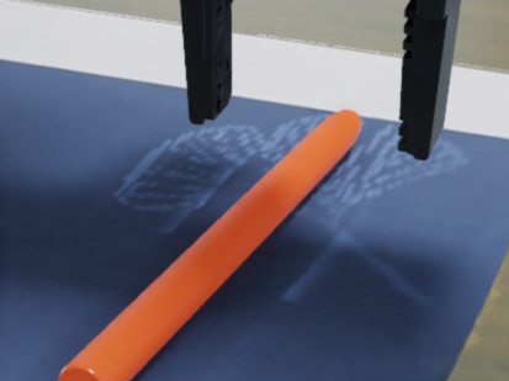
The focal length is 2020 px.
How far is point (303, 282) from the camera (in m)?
0.47
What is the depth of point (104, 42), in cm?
61.4
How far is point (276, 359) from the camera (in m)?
0.44
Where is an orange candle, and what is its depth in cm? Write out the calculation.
Location: (289, 188)
Edge pixels: (196, 240), (230, 274)
Apparent span = sqrt((230 - 196)^2 + (274 - 240)^2) = 48 px
Actual span ≈ 1.1 cm
Depth = focal length * actual span / apparent span = 2020 * 1.1 / 48 = 46.3 cm
